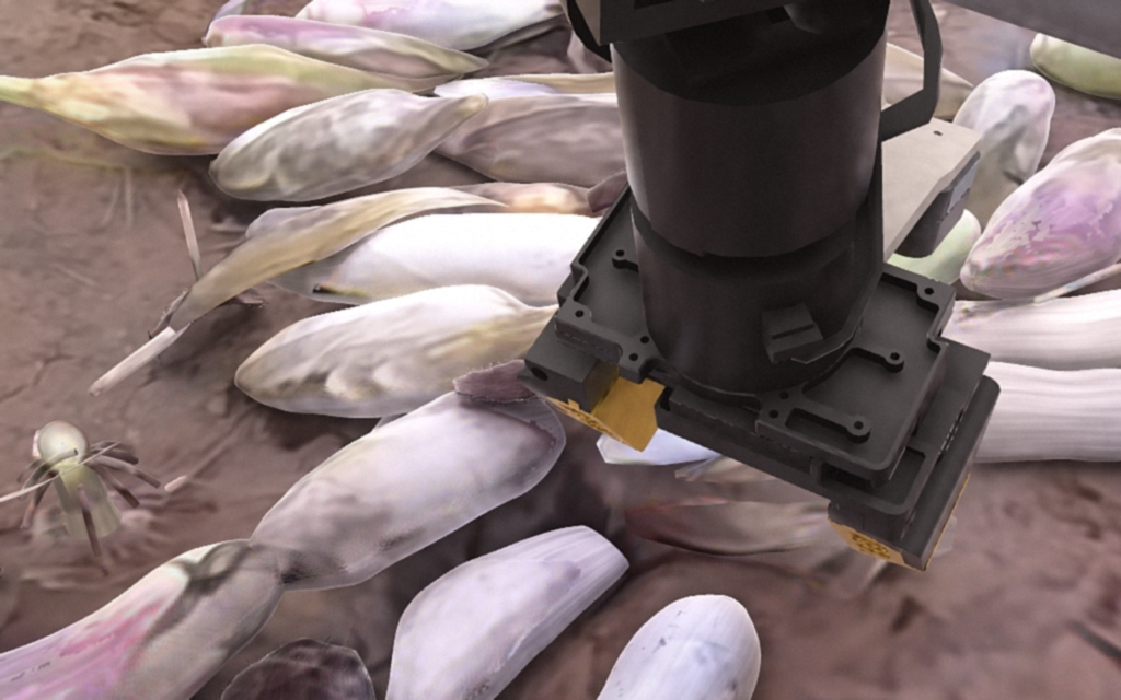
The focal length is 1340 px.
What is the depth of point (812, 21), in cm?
26.1
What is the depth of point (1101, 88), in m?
0.907
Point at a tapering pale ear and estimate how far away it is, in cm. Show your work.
Position in the image: (483, 609)
Opposite edges: (450, 571), (533, 657)
Span in the image = √((533 - 450)² + (657 - 571)²) = 120 px
True span ≈ 5.1 cm
Depth = focal length × true span / span in the image = 1340 × 5.1 / 120 = 56.9 cm
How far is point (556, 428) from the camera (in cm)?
61.4
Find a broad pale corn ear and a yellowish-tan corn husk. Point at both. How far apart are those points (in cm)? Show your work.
Broad pale corn ear: at (506, 453), depth ≈ 58.8 cm
Yellowish-tan corn husk: at (251, 264), depth ≈ 69.1 cm
Difference in the image plane ≈ 16.3 cm
Depth difference = 69.1 - 58.8 = 10.3 cm
Total distance = √(difference in the image plane² + depth difference²) = √(16.3² + 10.3²) = 19.3 cm
